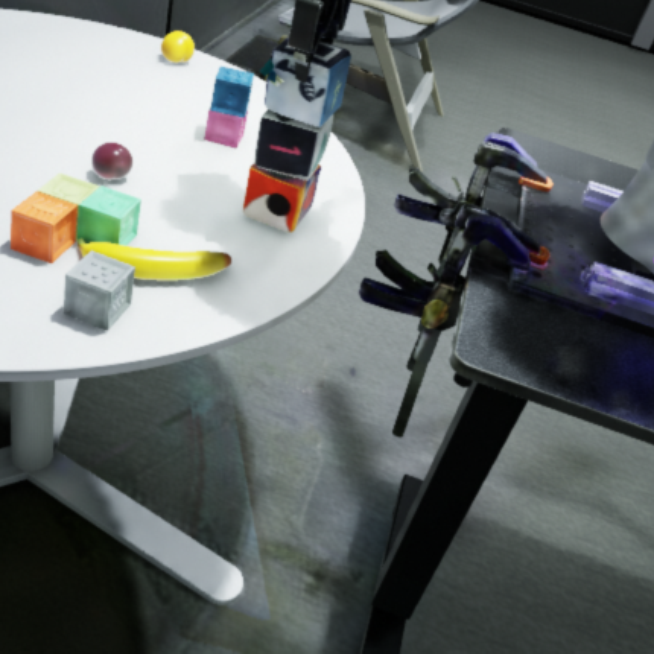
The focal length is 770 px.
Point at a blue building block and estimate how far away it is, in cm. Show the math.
Location: (228, 90)
Opposite edges: (227, 113), (236, 70)
Size in the image = √((236 − 227)² + (113 − 70)²) = 44 px
Physical size ≈ 7.2 cm
Depth = focal length × physical size / size in the image = 770 × 7.2 / 44 = 126.0 cm
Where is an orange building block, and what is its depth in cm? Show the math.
Location: (53, 231)
Opposite edges: (10, 216), (75, 238)
Size in the image = √((75 − 10)² + (238 − 216)²) = 69 px
Physical size ≈ 8.3 cm
Depth = focal length × physical size / size in the image = 770 × 8.3 / 69 = 92.6 cm
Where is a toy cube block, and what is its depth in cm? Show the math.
Location: (277, 192)
Opposite edges: (246, 188), (313, 200)
Size in the image = √((313 − 246)² + (200 − 188)²) = 68 px
Physical size ≈ 9.7 cm
Depth = focal length × physical size / size in the image = 770 × 9.7 / 68 = 109.8 cm
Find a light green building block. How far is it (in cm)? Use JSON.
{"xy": [69, 192], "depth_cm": 92.0}
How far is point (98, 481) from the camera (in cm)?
152.3
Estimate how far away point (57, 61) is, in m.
1.335
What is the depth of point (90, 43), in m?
1.432
